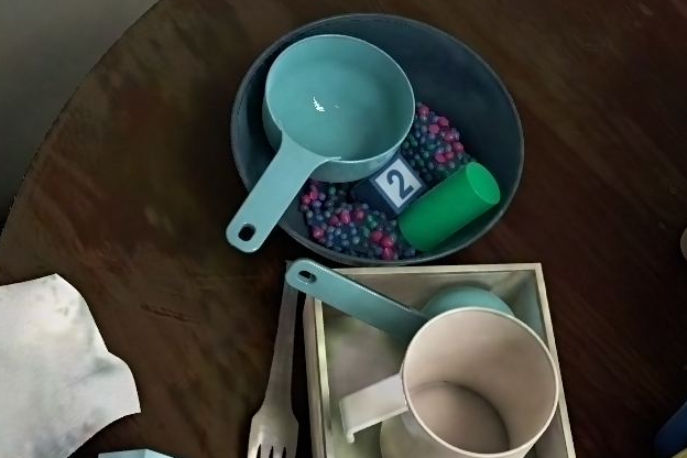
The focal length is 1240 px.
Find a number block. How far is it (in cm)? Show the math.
Pixel: (399, 178)
Edge pixels: (376, 171), (406, 207)
Apparent span = sqrt((406 - 376)**2 + (207 - 171)**2) = 47 px
Physical span ~ 2.8 cm
Distance = focal length * physical span / apparent span = 1240 * 2.8 / 47 = 73.9 cm
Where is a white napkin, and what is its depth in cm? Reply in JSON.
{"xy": [29, 357], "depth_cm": 70.3}
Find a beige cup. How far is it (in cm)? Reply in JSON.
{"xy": [504, 421], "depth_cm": 70.7}
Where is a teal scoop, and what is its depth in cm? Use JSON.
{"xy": [353, 295], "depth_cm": 67.5}
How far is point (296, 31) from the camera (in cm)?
76.9
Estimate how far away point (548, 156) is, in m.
0.82
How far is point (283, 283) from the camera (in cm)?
75.1
